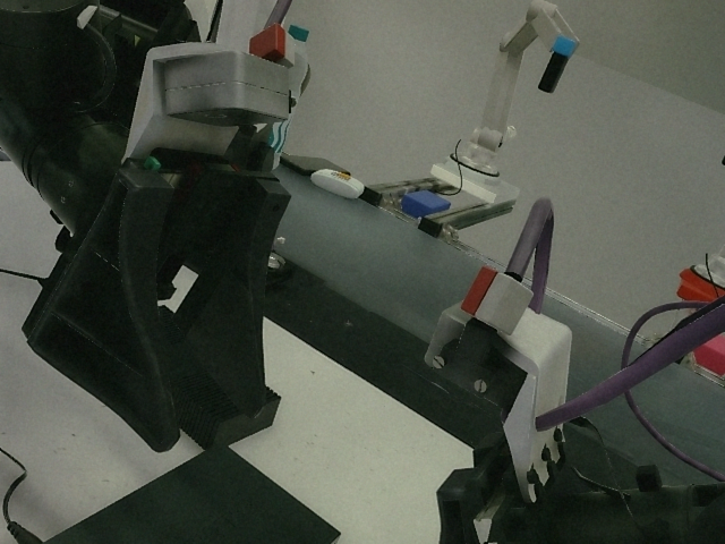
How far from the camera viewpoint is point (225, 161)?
34.9cm

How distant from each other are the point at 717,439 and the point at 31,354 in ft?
2.39

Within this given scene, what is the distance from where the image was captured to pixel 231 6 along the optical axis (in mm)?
599

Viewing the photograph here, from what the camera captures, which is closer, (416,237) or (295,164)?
(416,237)

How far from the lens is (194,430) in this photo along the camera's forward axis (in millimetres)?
479

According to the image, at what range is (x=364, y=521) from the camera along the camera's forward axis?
1.541 feet

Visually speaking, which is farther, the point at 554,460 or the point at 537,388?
the point at 554,460

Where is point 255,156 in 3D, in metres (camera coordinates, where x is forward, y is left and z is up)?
(0.683, 0.106, 0.114)

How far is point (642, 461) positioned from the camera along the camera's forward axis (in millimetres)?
686

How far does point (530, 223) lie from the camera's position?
0.857 feet

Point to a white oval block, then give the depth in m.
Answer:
(325,177), 1.139 m

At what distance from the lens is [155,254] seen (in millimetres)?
299

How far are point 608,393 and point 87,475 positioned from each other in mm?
324

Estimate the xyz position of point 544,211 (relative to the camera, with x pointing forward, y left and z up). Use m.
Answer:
(0.271, -0.071, 0.024)

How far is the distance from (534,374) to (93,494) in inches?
11.48

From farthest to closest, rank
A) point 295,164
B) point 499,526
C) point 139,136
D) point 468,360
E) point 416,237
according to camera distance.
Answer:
point 295,164, point 416,237, point 139,136, point 468,360, point 499,526

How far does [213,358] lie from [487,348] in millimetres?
175

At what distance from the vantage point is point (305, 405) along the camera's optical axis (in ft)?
1.87
